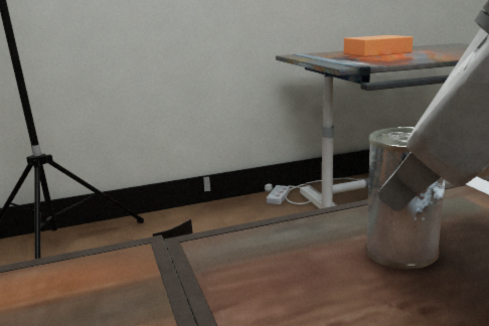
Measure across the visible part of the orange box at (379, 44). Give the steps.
Actual size ≈ 30.3 cm
Endpoints: (344, 47), (412, 43)
Size in pixels = sqrt((412 - 344)^2 + (47 - 43)^2) = 68 px
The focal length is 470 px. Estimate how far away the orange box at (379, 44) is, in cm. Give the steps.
Depth = focal length * actual size / size in pixels = 470 * 30.3 / 68 = 209.4 cm
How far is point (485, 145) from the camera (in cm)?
21.0
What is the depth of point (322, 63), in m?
1.851
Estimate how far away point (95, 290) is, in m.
0.320
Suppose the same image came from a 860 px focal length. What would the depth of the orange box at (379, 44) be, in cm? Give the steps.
Depth = focal length * actual size / size in pixels = 860 * 30.3 / 68 = 383.2 cm
